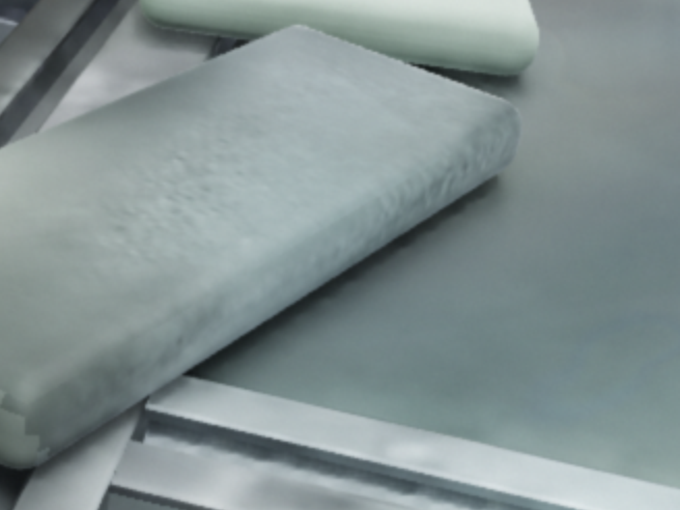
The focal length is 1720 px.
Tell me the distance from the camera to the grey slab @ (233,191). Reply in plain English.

268 mm, roughly.

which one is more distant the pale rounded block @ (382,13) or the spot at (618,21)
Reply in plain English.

Probably the spot at (618,21).

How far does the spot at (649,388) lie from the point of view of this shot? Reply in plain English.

Looks like 268 mm.

